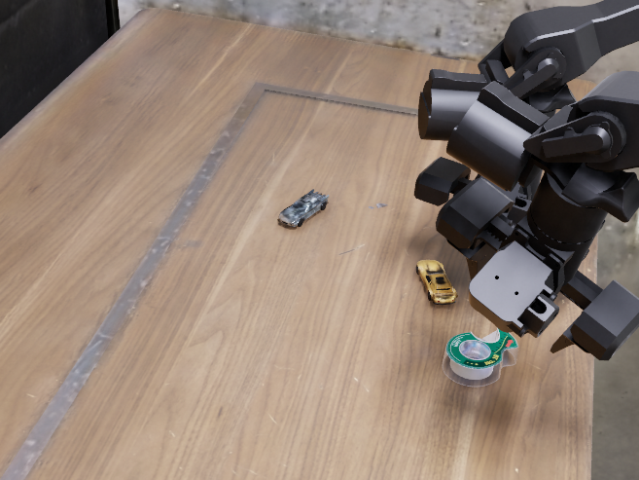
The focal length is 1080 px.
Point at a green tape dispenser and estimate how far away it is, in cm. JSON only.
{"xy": [479, 369], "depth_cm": 102.3}
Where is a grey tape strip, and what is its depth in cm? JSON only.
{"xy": [10, 478], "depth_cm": 87.0}
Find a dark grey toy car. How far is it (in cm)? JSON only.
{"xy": [305, 206], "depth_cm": 124.6}
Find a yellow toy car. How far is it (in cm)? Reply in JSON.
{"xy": [434, 284], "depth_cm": 114.1}
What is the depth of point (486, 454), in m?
0.959
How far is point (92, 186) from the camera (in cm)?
126.1
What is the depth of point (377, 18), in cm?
168.9
